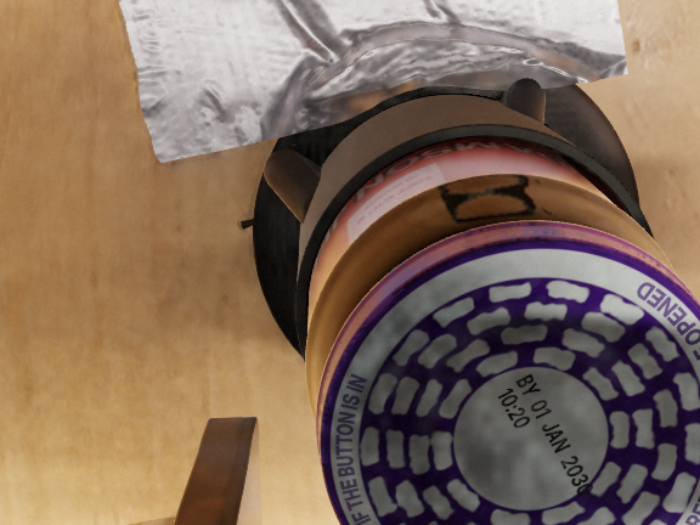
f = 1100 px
> Which is closest to the camera between point (405, 197) and point (466, 408)?
Point (466, 408) sits closer.
> Which is closest to the camera between point (512, 113) and point (536, 517)?
Point (536, 517) sits closer.
> Which is closest to the camera between point (270, 23) and point (328, 329)?
Point (328, 329) sits closer.
> Estimate the camera's range to point (46, 154).
11.6 inches from the camera.
> Can you measure point (46, 154) to point (405, 197)?
It's about 5.2 inches.
